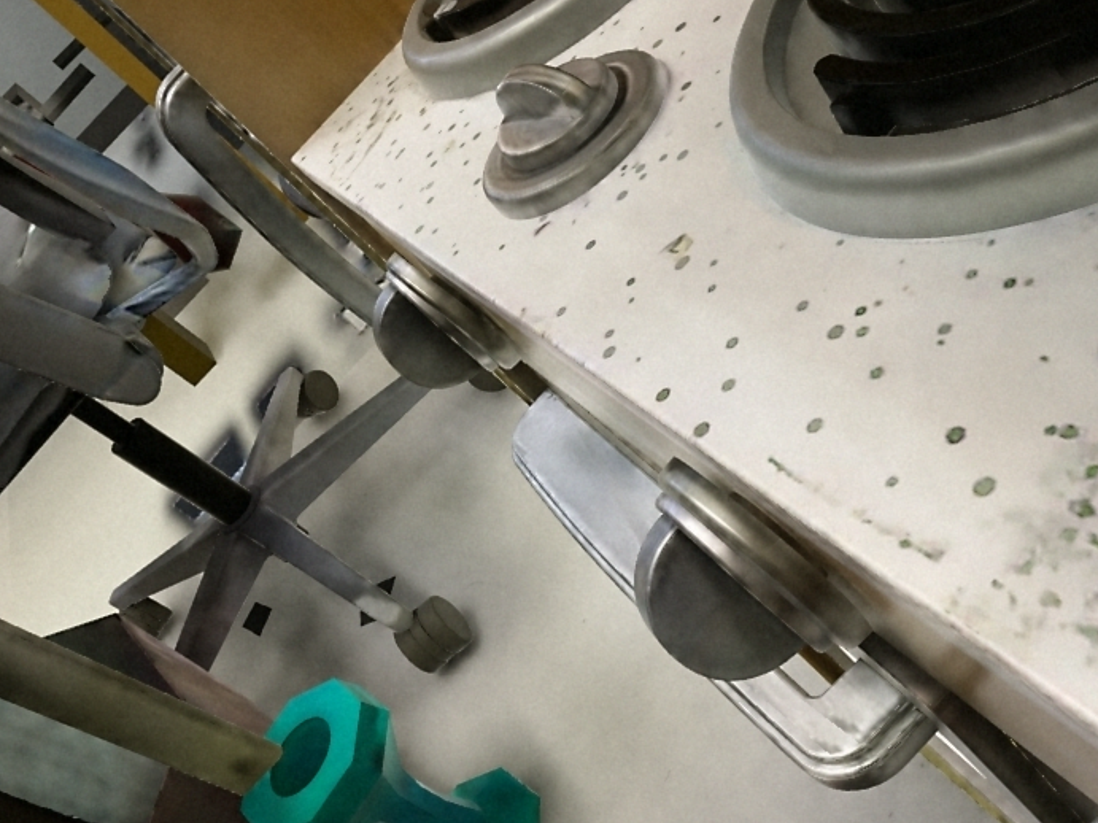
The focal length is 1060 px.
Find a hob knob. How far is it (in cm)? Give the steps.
Position in the image: (577, 99)
Opposite edges: (552, 67), (562, 157)
Apparent size = √((562 - 552)² + (157 - 67)²) = 91 px
True size ≈ 2.1 cm
Distance from the camera = focal length · true size / apparent size = 1060 · 2.1 / 91 = 24.5 cm
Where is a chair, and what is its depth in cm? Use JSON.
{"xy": [30, 343], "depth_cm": 82.7}
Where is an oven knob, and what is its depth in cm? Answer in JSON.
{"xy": [704, 618], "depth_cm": 22.6}
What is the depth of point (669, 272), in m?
0.21
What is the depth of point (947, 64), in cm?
16.5
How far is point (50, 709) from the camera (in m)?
0.27
